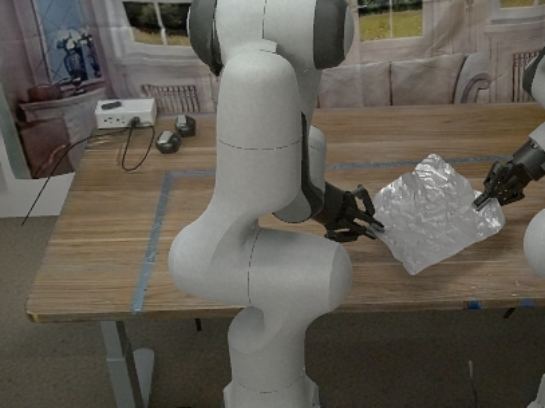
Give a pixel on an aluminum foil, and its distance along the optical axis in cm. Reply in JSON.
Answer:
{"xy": [446, 229], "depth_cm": 175.1}

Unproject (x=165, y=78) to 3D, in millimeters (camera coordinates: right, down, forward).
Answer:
(-266, -313, 2245)

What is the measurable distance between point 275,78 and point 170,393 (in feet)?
5.70

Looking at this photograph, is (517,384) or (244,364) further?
(517,384)

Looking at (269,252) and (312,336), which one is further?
(312,336)

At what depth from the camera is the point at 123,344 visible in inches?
90.00

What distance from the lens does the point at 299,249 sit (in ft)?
3.88

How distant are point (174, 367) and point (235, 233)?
5.398 feet

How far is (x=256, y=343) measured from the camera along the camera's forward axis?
1.26 metres

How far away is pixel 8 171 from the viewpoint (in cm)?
328.8

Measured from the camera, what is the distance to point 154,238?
187.9 cm

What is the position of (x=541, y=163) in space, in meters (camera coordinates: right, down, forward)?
(0.527, -0.079, 1.723)

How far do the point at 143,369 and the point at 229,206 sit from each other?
164.1cm

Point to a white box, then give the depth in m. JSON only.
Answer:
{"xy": [119, 115], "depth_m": 2.223}

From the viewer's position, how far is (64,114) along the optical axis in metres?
2.29

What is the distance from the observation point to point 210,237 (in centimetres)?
118.4

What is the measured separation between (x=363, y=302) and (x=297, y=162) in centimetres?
59.8

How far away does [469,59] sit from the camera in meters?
2.22

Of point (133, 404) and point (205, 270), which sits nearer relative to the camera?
point (205, 270)
